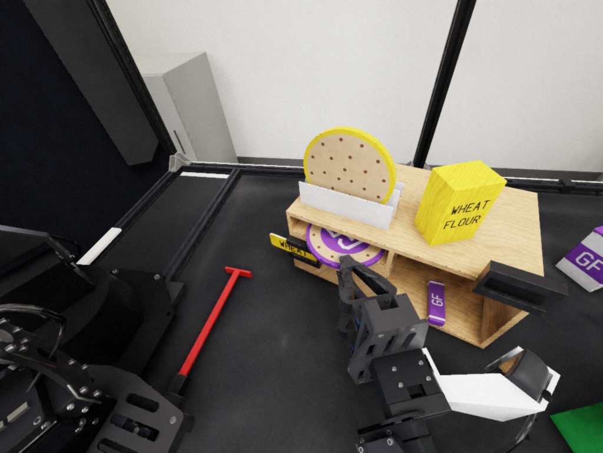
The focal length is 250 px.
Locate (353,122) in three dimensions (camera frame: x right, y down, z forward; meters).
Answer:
(0.335, -0.669, 1.601)

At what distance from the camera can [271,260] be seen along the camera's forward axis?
1.439ft

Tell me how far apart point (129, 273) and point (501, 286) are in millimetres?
508

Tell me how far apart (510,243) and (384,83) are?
1429 mm

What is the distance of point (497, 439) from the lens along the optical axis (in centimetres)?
25.7

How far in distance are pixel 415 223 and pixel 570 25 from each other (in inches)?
62.86

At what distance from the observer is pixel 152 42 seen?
1506 millimetres

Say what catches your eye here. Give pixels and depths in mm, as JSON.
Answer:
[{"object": "flour", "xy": [452, 199], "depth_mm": 227}, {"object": "bar", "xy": [439, 299], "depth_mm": 345}, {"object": "red stick", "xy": [178, 384], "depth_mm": 300}]

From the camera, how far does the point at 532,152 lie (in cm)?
151.0

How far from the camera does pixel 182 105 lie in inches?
52.07

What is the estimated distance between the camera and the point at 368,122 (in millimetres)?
1584

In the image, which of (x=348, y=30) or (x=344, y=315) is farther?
(x=348, y=30)

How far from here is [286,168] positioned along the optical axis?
60.9cm

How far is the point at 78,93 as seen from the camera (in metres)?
0.461

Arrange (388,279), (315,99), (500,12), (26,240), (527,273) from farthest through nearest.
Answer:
(315,99) → (500,12) → (388,279) → (26,240) → (527,273)

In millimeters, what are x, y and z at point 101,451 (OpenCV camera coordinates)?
(-149, 168, 186)

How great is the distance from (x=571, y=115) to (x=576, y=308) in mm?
1625

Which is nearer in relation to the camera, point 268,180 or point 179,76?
point 268,180
